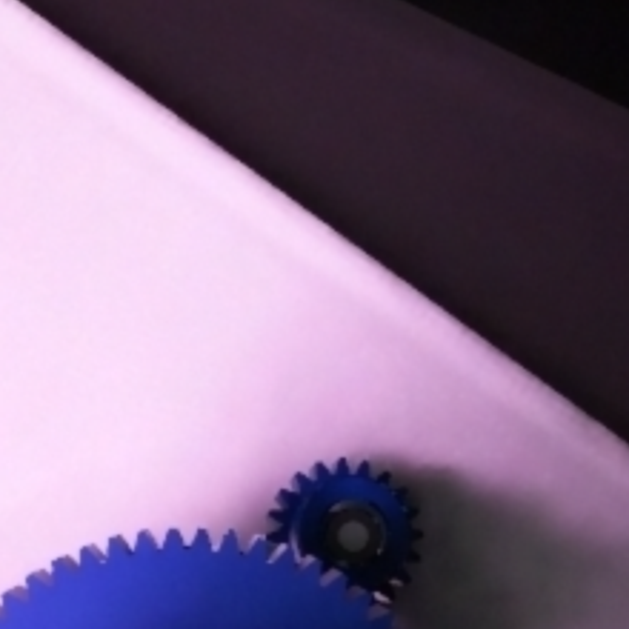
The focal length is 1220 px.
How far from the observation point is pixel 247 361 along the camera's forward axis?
0.606 feet

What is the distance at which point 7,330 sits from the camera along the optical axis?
0.182m

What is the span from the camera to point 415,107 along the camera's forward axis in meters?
0.203

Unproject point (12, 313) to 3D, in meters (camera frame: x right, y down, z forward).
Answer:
(-0.046, 0.000, 0.183)

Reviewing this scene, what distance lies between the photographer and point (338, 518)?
16.2cm

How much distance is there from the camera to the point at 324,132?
20.1 cm

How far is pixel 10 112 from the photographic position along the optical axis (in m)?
0.190

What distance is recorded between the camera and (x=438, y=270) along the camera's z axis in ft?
0.648

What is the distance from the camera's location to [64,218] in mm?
187

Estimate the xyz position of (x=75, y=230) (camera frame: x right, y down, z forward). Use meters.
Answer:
(-0.037, -0.013, 0.187)

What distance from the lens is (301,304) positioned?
0.187 metres

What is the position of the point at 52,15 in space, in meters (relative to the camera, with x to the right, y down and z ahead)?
(-0.043, -0.049, 0.201)
